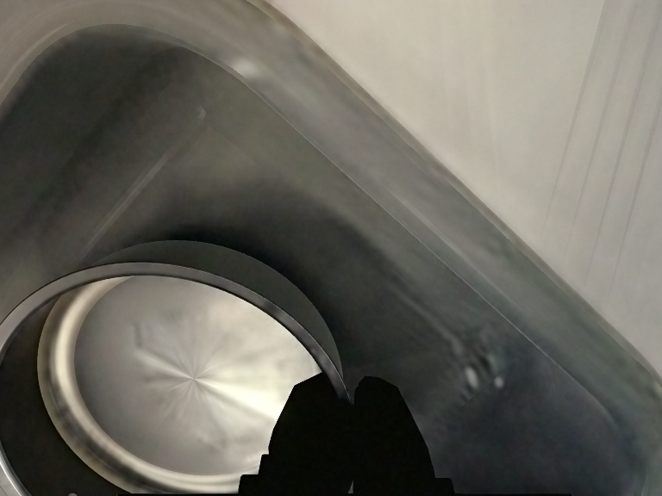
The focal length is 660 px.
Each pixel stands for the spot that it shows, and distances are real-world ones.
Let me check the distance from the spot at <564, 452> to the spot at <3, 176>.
Close to 15.4 centimetres.
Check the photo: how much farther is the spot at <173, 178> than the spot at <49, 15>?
Just about 8.2 centimetres.
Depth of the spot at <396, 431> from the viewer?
15.5 centimetres from the camera.
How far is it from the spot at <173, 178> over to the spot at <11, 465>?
~9.0 centimetres
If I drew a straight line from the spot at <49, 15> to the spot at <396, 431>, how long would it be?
Close to 11.3 centimetres.
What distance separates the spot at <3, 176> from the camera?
Depth: 14.3 centimetres.
